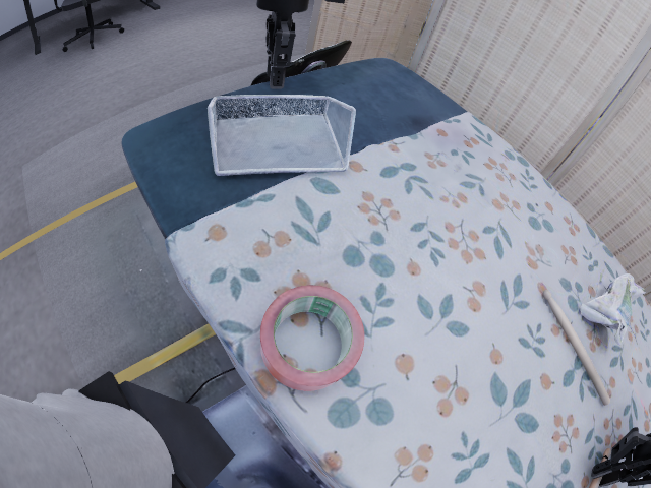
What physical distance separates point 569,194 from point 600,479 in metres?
0.692

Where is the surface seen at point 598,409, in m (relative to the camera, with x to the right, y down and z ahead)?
(0.440, 0.266, 0.337)

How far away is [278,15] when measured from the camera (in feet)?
1.174

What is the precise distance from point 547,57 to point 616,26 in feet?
0.645

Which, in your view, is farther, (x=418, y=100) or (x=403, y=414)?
(x=418, y=100)

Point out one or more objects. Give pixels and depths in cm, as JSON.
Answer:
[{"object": "red tape roll", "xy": [345, 311], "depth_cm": 31.8}, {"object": "white wire mesh tray", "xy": [243, 148], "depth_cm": 47.5}]

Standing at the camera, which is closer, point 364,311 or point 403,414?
point 403,414

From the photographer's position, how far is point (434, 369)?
1.132ft

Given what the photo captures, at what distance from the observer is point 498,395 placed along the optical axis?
337mm

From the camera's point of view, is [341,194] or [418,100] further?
[418,100]

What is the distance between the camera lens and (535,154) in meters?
0.699

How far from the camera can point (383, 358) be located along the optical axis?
1.126 ft

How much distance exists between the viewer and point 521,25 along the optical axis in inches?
20.62

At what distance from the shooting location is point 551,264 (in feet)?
1.563

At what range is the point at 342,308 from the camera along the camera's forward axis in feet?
1.048

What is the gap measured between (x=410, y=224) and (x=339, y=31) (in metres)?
1.039

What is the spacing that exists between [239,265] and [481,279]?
0.333 m

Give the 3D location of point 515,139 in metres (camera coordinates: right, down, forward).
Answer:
(0.500, -0.275, 0.719)
